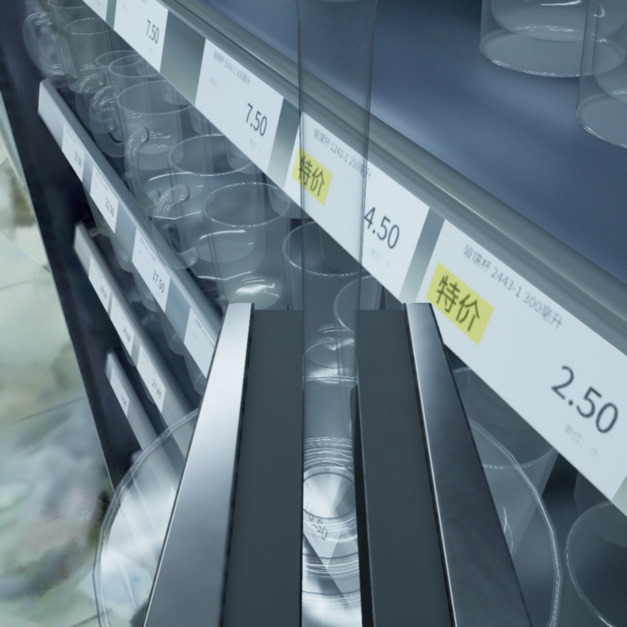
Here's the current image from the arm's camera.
**Camera distance of point (446, 593)? [millimetres]**
77

**Give the depth of point (293, 442) relative to the camera. [millimetres]**
93

**Given point (237, 332) and point (206, 581), return the one farther from the camera.**
point (237, 332)

**What's the depth to point (364, 460)? [millimetres]**
92

**If I'm looking through this camera, how far away is point (441, 416)? [millimetres]**
96

**Range to point (465, 575)? [millimetres]**
78

